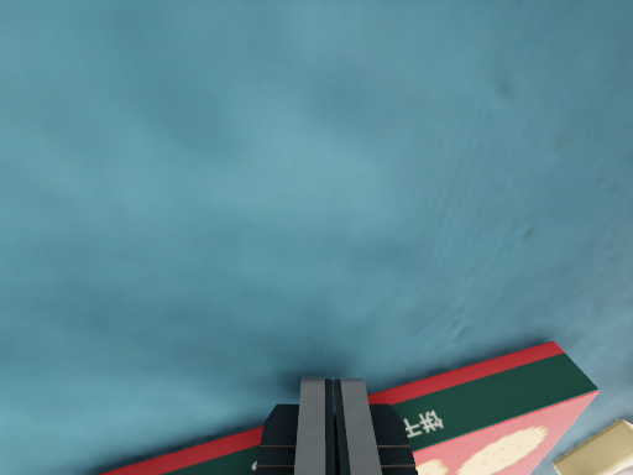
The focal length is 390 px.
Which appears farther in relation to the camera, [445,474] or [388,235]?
[445,474]

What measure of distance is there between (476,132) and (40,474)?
0.368ft

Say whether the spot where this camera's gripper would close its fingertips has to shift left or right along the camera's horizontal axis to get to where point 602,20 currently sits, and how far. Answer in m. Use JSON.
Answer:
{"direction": "right", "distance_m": 0.040}

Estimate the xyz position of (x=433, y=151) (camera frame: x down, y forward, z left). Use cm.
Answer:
(-1.4, 6.4, -1.9)

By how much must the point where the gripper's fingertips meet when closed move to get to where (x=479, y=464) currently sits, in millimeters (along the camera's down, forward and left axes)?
(23, 29, -43)

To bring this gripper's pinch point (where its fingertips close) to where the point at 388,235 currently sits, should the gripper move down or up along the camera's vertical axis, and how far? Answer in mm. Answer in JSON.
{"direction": "up", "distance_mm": 42}

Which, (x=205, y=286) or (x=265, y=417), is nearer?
(x=205, y=286)

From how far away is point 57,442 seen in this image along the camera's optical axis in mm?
80

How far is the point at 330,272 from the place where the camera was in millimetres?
74

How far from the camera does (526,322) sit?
108 mm

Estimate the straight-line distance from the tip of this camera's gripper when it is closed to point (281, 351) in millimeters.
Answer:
20

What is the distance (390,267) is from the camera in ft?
0.256

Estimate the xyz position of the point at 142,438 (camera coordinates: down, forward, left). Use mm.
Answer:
(45, 88, 39)

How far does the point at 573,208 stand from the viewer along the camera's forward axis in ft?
0.275

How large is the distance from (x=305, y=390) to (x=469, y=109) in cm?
6.0

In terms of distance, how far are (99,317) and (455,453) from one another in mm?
90

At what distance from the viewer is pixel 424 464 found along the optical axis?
0.098 m

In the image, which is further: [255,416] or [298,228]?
[255,416]

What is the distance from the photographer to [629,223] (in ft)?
0.308

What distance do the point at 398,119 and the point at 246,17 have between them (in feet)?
0.084

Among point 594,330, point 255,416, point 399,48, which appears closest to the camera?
point 399,48

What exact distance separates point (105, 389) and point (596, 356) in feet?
0.504

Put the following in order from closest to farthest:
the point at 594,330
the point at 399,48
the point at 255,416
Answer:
the point at 399,48 → the point at 255,416 → the point at 594,330

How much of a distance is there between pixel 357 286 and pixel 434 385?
46mm

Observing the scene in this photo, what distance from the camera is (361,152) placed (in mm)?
60

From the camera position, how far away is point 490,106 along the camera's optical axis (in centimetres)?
6.2

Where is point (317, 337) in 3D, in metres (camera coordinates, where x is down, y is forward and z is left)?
(0.022, 0.085, 0.000)
